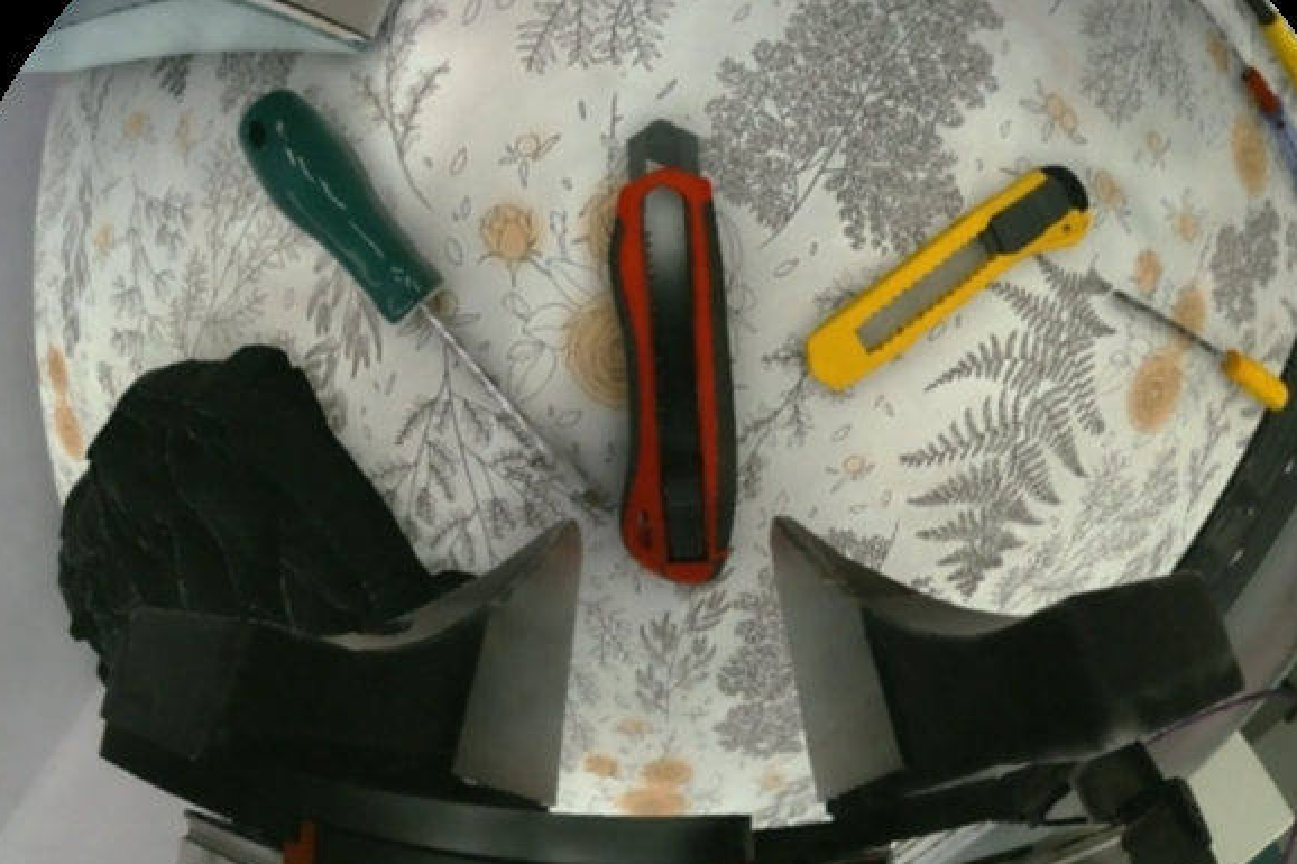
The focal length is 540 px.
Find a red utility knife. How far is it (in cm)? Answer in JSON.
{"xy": [698, 479], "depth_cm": 18.4}
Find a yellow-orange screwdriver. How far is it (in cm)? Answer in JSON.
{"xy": [1244, 369], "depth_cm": 14.8}
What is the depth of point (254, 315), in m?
0.161
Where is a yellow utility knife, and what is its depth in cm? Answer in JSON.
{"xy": [997, 234], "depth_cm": 13.9}
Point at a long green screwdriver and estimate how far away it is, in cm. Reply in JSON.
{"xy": [333, 207], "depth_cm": 12.3}
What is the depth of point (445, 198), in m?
0.147
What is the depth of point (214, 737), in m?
0.028
